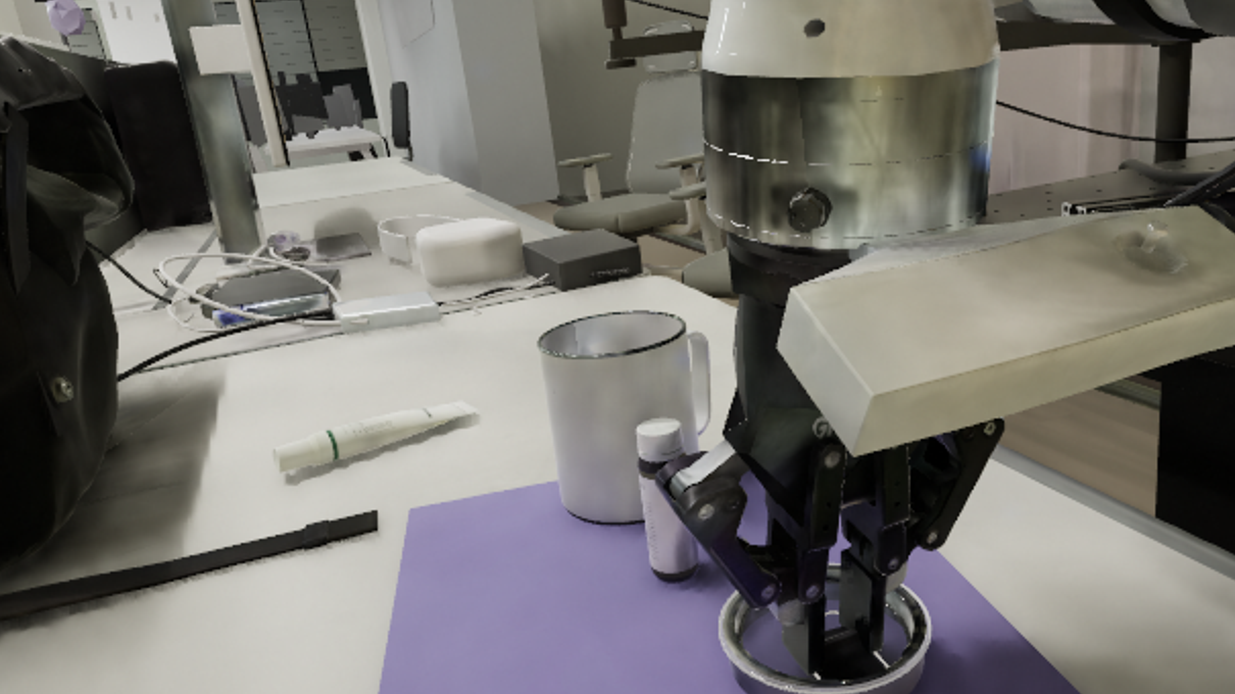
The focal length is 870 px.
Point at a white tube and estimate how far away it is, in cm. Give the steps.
Position in the image: (354, 437)
Opposite edges: (332, 444), (473, 407)
Size in pixels = √((473 - 332)² + (444 - 407)²) = 146 px
True size ≈ 10.5 cm
Depth = focal length · true size / size in pixels = 870 · 10.5 / 146 = 62.6 cm
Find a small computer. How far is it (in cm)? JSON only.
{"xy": [576, 254], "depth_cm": 106.7}
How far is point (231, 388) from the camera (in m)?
0.81
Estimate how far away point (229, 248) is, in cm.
143.3
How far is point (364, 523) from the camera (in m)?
0.51
